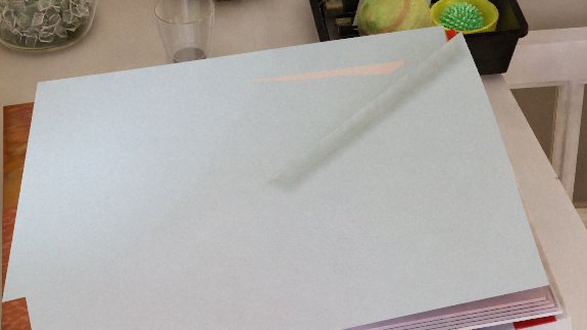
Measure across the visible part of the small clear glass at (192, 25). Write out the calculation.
True size ≈ 4.7 cm
Edges: (158, 30), (214, 22)
Size in pixels = sqrt((214 - 158)^2 + (30 - 22)^2) = 57 px
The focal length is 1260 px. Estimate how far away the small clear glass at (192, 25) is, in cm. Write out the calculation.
Depth = focal length * true size / size in pixels = 1260 * 4.7 / 57 = 103.9 cm
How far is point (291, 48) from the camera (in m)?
0.87
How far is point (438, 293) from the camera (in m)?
0.67
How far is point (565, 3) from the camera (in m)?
1.38
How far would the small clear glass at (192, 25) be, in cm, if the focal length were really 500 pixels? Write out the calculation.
Depth = focal length * true size / size in pixels = 500 * 4.7 / 57 = 41.2 cm
